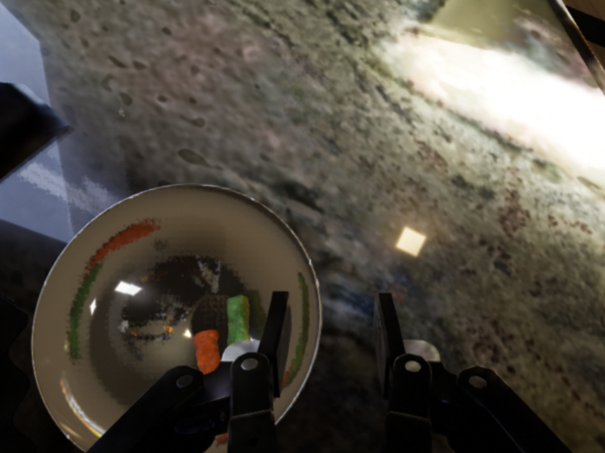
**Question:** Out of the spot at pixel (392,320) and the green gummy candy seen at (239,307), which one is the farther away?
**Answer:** The green gummy candy seen at (239,307)

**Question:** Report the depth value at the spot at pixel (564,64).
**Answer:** ~26.7 cm

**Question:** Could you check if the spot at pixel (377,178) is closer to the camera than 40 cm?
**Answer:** Yes

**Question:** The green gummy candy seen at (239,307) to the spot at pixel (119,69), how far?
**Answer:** ~18.9 cm

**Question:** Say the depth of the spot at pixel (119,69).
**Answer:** ~28.6 cm

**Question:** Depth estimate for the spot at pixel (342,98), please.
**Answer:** ~27.0 cm

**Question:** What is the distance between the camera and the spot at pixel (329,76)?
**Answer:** ~27.5 cm

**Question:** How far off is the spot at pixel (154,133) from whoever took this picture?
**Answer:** ~27.1 cm

